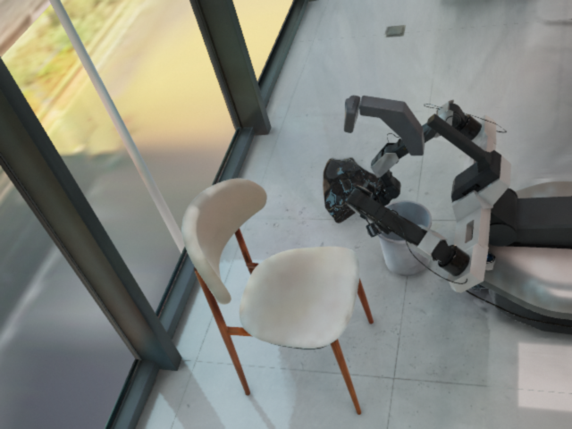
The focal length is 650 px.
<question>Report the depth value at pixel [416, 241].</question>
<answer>approx. 2.02 m</answer>
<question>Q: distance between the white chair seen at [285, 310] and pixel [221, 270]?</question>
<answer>approx. 0.86 m</answer>
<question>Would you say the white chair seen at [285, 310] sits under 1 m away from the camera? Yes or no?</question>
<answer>no</answer>
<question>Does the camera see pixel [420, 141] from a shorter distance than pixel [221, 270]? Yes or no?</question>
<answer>yes</answer>
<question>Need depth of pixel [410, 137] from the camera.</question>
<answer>approx. 2.12 m</answer>
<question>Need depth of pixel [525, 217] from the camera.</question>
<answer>approx. 2.24 m</answer>
